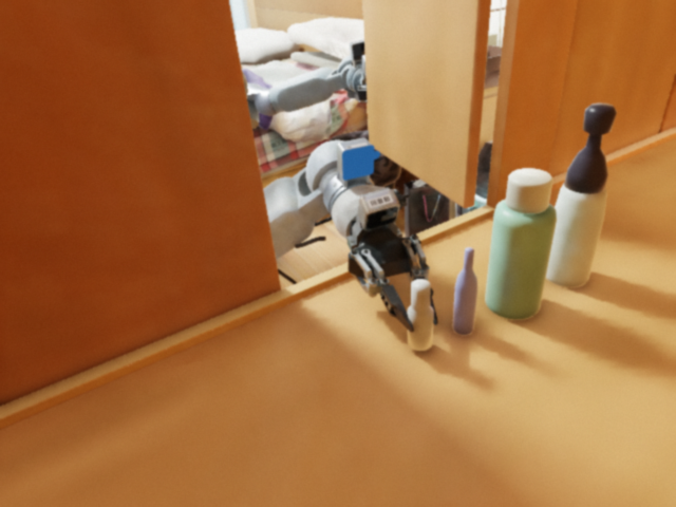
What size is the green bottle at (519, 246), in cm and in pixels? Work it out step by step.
Physical span ≈ 17.3 cm
Edges: (506, 318), (534, 169)
Span in the image = √((534 − 506)² + (318 − 169)²) = 152 px
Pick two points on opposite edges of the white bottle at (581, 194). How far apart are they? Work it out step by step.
Physical span ≈ 21.9 cm
Edges: (570, 287), (593, 103)
Span in the image = √((593 − 570)² + (287 − 103)²) = 185 px
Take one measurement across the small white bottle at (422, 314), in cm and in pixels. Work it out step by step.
Physical span ≈ 2.7 cm
Edges: (407, 314), (434, 314)
Span in the image = 434 − 407 = 27 px
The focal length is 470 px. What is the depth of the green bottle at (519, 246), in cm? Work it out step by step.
Distance from the camera = focal length × physical span / span in the image = 470 × 17.3 / 152 = 53.5 cm
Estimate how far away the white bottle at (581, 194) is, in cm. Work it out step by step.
Distance from the camera = focal length × physical span / span in the image = 470 × 21.9 / 185 = 55.6 cm
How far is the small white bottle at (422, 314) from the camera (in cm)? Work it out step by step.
Distance from the camera = focal length × physical span / span in the image = 470 × 2.7 / 27 = 47.0 cm
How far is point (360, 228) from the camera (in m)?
0.575
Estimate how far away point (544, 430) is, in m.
0.428
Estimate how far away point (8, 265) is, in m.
0.440
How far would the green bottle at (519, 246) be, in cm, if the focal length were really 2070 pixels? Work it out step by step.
Distance from the camera = focal length × physical span / span in the image = 2070 × 17.3 / 152 = 235.6 cm
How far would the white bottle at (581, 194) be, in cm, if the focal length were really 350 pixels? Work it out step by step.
Distance from the camera = focal length × physical span / span in the image = 350 × 21.9 / 185 = 41.4 cm
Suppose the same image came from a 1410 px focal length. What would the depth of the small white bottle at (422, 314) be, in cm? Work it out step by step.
Distance from the camera = focal length × physical span / span in the image = 1410 × 2.7 / 27 = 141.0 cm
